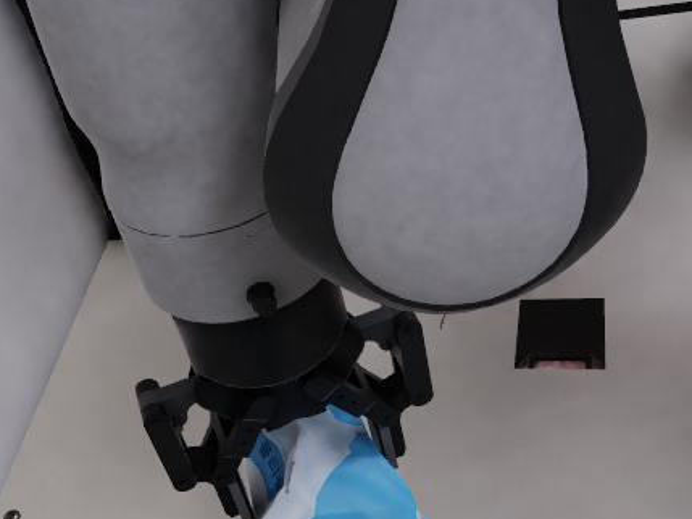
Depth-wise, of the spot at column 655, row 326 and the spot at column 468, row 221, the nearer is the spot at column 468, row 221.
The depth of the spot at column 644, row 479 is 66.0 cm.
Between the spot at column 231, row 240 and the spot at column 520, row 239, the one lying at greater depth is the spot at column 231, row 240.
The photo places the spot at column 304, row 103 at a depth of 26.0 cm.
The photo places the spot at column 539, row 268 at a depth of 27.7 cm.
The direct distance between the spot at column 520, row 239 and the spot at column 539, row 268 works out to 1.5 cm.
